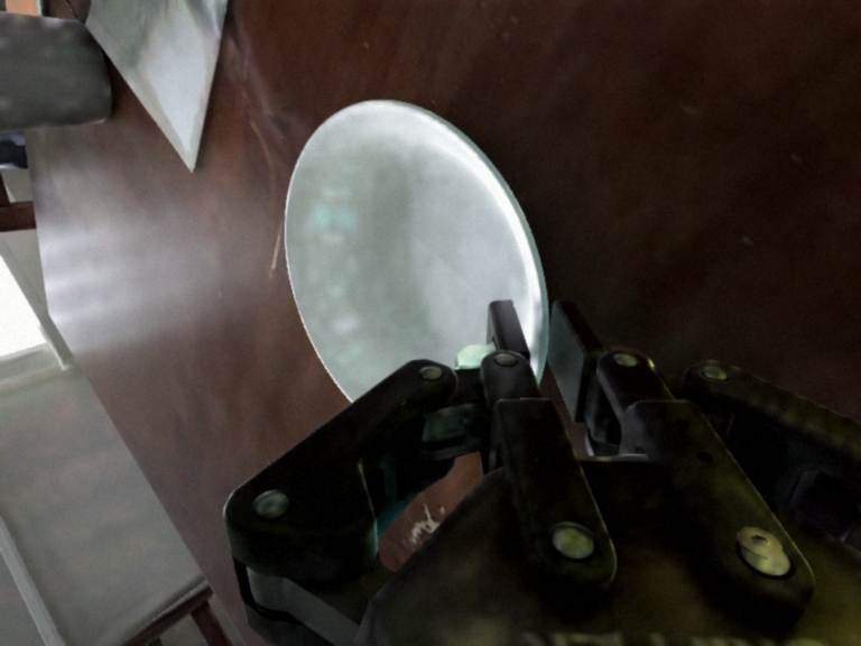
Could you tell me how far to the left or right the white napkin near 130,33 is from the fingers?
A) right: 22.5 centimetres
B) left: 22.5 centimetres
B)

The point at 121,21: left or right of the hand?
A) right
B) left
B)

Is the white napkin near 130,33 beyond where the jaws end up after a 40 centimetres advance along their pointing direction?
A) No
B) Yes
A)

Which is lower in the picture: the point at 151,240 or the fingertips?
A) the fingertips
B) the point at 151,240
A)

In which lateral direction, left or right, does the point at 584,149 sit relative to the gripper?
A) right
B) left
A)

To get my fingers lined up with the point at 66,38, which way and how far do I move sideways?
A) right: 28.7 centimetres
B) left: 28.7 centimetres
B)

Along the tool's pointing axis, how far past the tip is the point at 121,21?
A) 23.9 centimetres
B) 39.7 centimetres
A)

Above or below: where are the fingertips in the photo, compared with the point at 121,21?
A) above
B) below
B)

